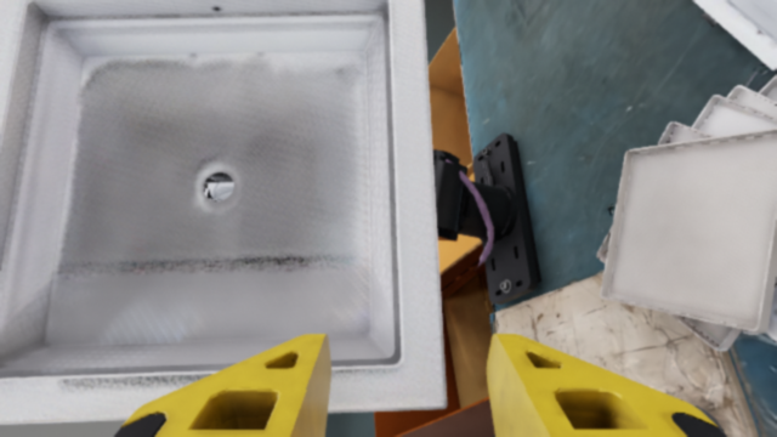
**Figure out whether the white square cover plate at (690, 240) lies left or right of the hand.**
Pretty sure it's right.

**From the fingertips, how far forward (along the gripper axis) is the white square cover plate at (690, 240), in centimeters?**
19.5 cm forward.

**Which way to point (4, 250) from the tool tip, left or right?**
Left for point (4, 250).

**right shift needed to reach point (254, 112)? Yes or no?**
no

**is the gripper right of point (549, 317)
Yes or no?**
no

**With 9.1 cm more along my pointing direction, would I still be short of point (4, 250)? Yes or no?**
no

